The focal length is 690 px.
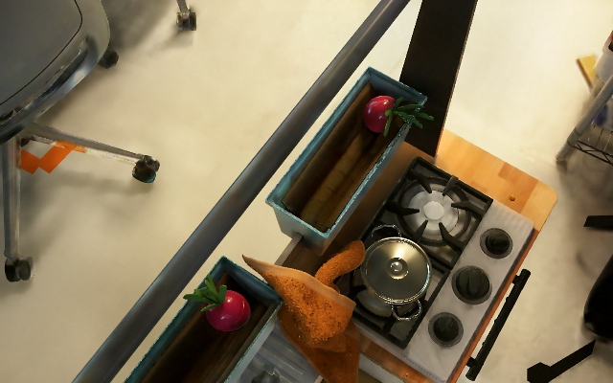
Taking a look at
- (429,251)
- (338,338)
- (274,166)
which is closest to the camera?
(274,166)

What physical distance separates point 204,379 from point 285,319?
142 millimetres

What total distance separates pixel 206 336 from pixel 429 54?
0.474 m

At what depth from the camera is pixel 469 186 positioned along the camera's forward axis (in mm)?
1083

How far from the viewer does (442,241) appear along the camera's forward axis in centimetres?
103.6

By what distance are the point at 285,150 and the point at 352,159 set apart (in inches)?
17.74

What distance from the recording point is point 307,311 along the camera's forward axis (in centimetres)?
82.9

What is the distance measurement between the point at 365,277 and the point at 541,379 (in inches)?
31.03

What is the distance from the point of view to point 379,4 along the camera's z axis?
0.618 metres

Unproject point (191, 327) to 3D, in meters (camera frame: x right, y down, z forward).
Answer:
(-0.141, 0.167, 0.849)

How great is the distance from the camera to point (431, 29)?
89.8 cm

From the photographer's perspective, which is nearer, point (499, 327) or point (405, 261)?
point (405, 261)

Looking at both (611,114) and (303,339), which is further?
(611,114)

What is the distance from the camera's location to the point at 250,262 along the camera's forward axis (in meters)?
0.869

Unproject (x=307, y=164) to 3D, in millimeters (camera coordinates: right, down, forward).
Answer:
(2, -37, 952)

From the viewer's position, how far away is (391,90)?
1006 millimetres

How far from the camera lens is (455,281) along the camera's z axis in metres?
1.020

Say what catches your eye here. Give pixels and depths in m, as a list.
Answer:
- pot lid (387, 263): 0.971 m
- black bar (494, 331): 1.067 m
- red radish toy (221, 316): 0.838 m
- orange towel (307, 301): 0.839 m
- stove knob (468, 281): 1.003 m
- red toy vegetable (380, 109): 0.973 m
